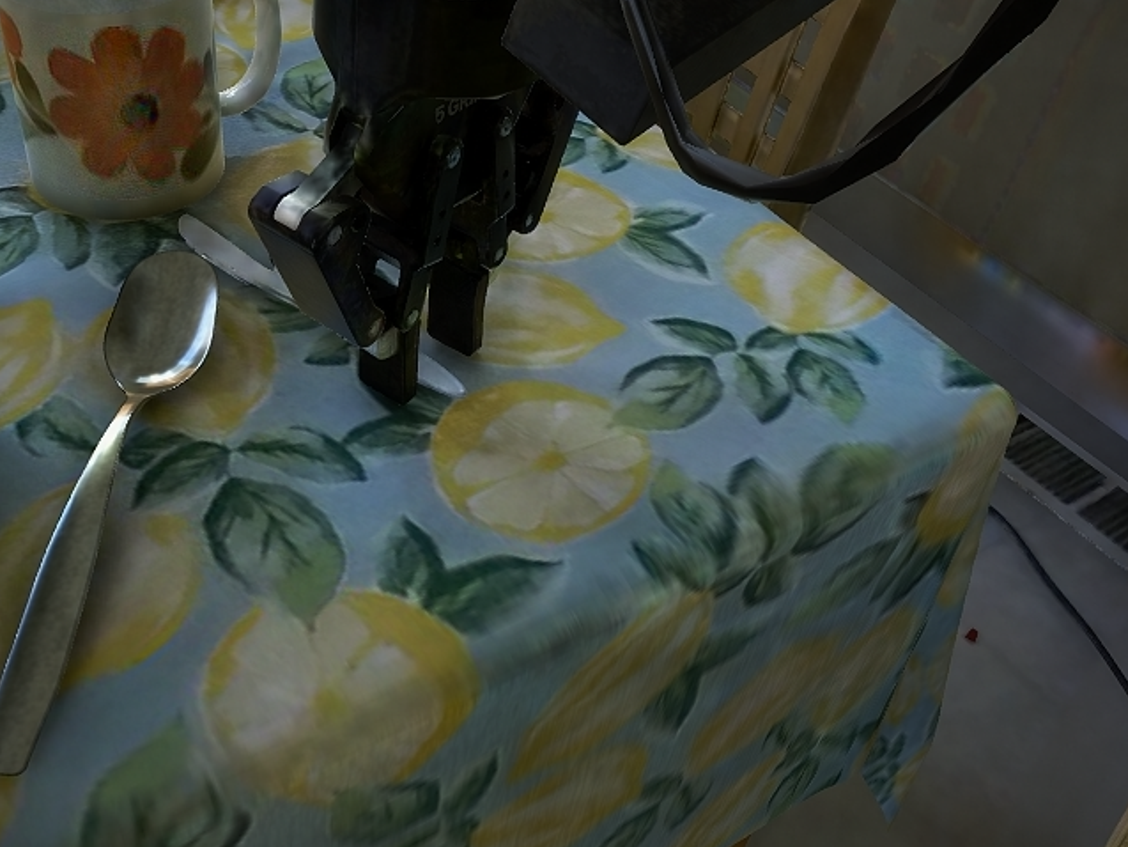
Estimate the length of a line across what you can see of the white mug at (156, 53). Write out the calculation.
Real size ≈ 11.9 cm
Edges: (12, 84), (281, 27)
Apparent size = √((281 - 12)² + (84 - 27)²) = 275 px
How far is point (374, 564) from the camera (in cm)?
36.4
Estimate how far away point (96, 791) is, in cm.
30.3
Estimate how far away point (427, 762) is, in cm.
34.9
